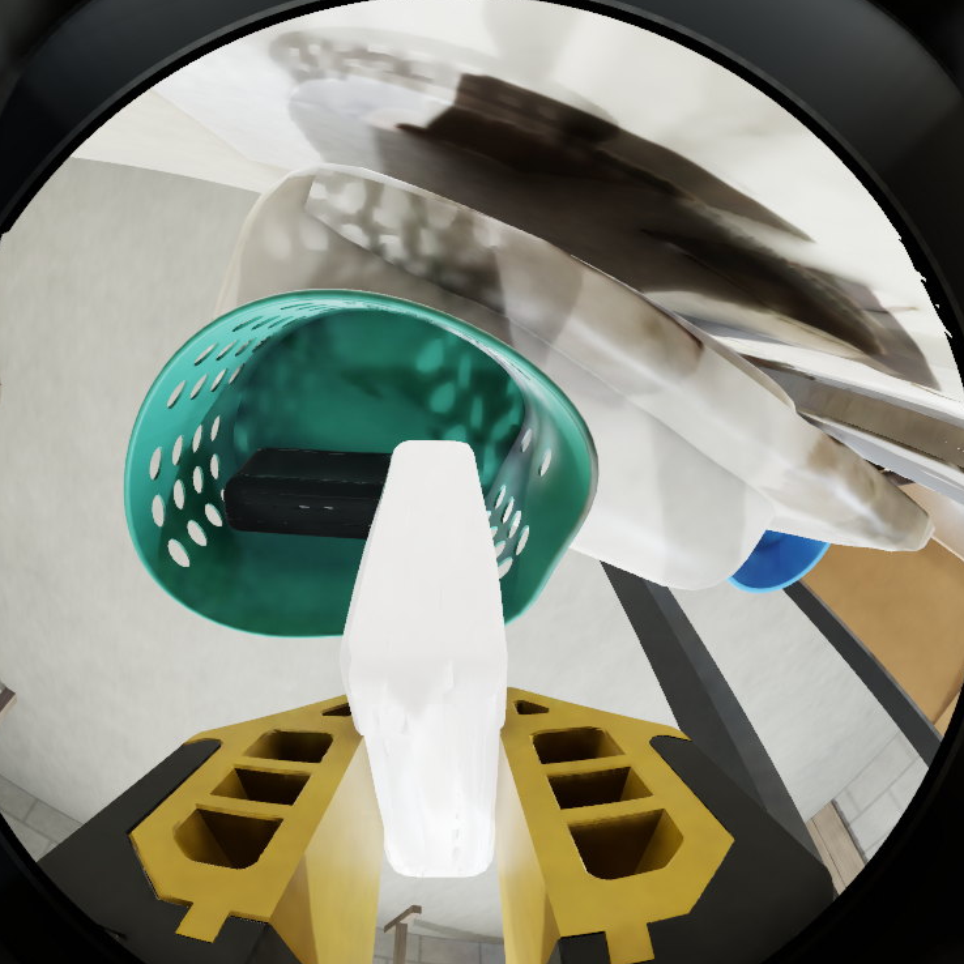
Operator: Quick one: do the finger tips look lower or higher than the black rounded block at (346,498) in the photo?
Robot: Lower
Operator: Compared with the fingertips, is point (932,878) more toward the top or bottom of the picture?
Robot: Bottom
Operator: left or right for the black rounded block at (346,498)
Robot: Left
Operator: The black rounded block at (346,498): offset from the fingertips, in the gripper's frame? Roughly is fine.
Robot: 0.04 m to the left, 0.02 m down, 0.16 m forward
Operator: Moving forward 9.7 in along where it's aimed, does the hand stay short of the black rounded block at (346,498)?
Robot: No
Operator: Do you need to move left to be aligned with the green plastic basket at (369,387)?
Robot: Yes
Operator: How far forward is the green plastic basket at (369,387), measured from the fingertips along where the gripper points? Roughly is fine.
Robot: 0.22 m
